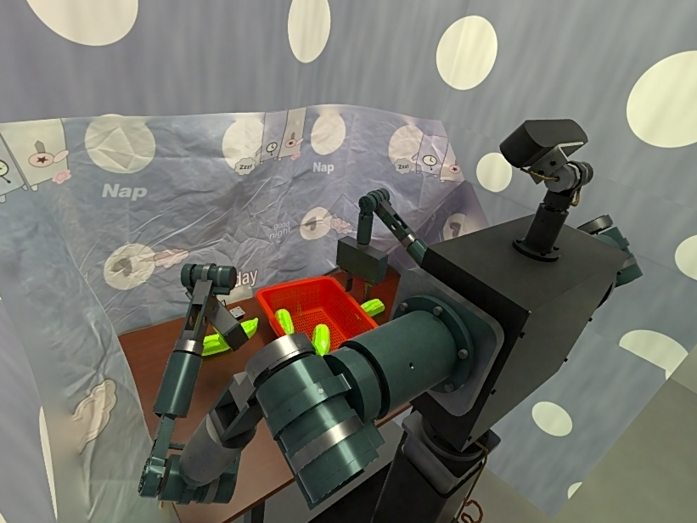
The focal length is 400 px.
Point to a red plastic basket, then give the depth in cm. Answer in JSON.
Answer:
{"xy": [328, 291], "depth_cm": 130.0}

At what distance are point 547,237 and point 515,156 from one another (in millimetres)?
129

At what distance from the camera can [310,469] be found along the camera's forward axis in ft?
1.168

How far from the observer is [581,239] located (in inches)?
25.68

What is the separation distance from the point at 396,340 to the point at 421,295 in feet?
0.290

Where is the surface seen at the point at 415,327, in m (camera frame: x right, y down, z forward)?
(0.079, 0.077, 0.471)

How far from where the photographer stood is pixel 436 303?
489mm

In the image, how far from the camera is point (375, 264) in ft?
3.574

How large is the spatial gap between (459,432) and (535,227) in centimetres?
31.2

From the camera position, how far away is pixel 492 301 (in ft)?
1.587

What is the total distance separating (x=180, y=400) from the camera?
63.7 centimetres

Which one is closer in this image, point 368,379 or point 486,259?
point 368,379

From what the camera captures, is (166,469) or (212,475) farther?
(166,469)

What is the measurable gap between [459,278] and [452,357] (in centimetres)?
10.2

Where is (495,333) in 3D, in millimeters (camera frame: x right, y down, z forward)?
(163, 80, 444)

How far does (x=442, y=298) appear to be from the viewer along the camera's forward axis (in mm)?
492

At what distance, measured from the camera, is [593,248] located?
630 millimetres

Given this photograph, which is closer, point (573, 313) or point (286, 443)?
point (286, 443)
